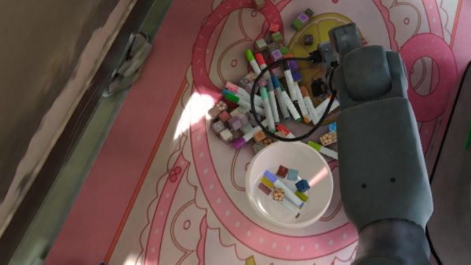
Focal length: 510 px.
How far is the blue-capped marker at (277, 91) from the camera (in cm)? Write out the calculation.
Physical size ≈ 10.5 cm
Edges: (272, 75), (287, 120)
Size in the image = sqrt((287 - 272)^2 + (120 - 75)^2) = 47 px
Distance from the camera = focal length * physical size / size in the image = 510 * 10.5 / 47 = 113.9 cm
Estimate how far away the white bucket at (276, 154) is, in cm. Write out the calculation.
Physical size ≈ 16.6 cm
Edges: (244, 185), (332, 185)
Size in the image = 332 - 244 = 88 px
Distance from the camera = focal length * physical size / size in the image = 510 * 16.6 / 88 = 96.2 cm
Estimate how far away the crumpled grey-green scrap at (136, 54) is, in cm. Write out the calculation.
Physical size ≈ 13.8 cm
Edges: (118, 90), (147, 35)
Size in the image = sqrt((147 - 118)^2 + (90 - 35)^2) = 62 px
Distance from the camera = focal length * physical size / size in the image = 510 * 13.8 / 62 = 113.5 cm
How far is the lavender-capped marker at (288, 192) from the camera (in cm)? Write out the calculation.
Physical size ≈ 7.5 cm
Edges: (275, 181), (302, 205)
Size in the image = sqrt((302 - 275)^2 + (205 - 181)^2) = 36 px
Distance from the camera = focal length * physical size / size in the image = 510 * 7.5 / 36 = 106.2 cm
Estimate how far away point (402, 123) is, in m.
0.602
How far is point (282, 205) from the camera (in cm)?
104.4
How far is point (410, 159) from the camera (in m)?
0.565
